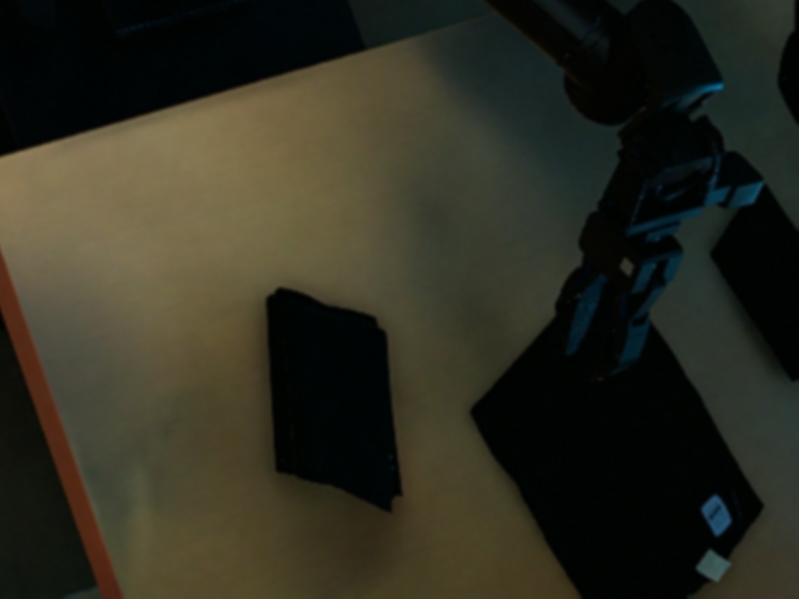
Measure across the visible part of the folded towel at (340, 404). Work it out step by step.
Real span ≈ 17.6 cm
Edges: (332, 314), (349, 493)
Span in pixels = √((349 − 332)² + (493 − 314)²) = 180 px
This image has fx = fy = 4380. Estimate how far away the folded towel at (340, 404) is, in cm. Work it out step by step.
Depth = focal length × real span / span in pixels = 4380 × 17.6 / 180 = 428.3 cm
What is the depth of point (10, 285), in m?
3.915
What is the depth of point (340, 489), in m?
4.122
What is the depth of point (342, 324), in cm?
413.2
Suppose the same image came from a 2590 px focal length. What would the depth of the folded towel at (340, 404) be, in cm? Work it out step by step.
Depth = focal length × real span / span in pixels = 2590 × 17.6 / 180 = 253.2 cm
